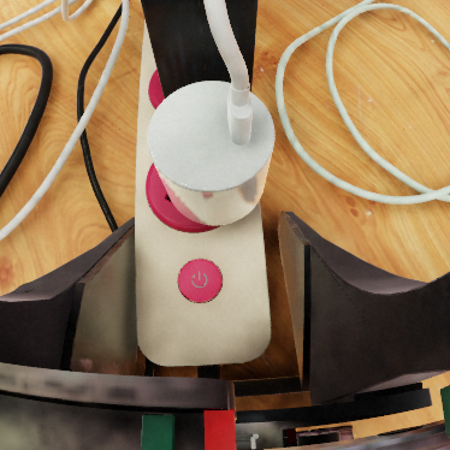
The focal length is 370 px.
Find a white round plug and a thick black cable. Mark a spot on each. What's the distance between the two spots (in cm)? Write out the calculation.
White round plug: at (206, 182), depth ≈ 9.3 cm
Thick black cable: at (47, 67), depth ≈ 18.3 cm
Difference across the image ≈ 12.2 cm
Depth difference = 18.3 - 9.3 = 9.0 cm
Straight-line distance = √(difference across the image² + depth difference²) = √(12.2² + 9.0²) = 15.2 cm
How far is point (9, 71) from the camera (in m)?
0.194
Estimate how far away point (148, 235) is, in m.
0.128
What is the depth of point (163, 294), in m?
0.122
